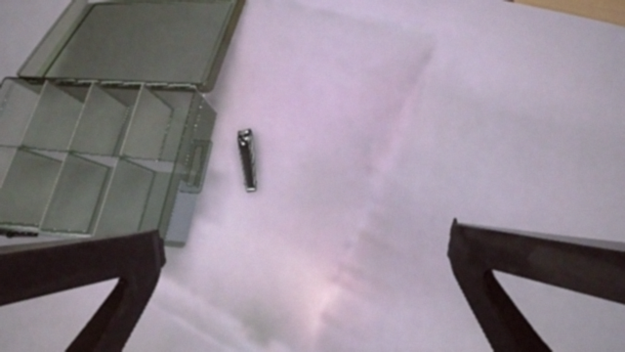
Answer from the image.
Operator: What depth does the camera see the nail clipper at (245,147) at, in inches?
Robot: Around 9.6 inches.
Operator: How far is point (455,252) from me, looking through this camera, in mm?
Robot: The camera is 91 millimeters from point (455,252).
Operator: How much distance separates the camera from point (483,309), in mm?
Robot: The depth is 78 millimeters.
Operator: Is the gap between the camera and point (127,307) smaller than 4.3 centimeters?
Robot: nope
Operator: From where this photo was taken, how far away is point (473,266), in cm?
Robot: It's roughly 8.2 centimeters from the lens.
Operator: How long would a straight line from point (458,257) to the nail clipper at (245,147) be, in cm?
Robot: 19.1 centimeters or so.
